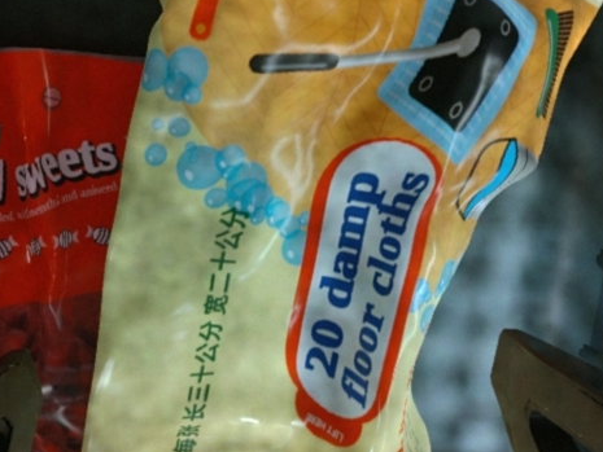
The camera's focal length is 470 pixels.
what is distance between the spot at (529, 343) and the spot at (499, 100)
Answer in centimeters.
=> about 6.6cm
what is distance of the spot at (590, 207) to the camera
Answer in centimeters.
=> about 17.6cm
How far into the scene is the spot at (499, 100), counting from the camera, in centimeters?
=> about 12.6cm
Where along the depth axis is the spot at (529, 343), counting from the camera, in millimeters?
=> about 89mm
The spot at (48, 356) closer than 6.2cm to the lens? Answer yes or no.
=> no
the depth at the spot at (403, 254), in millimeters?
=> about 128mm
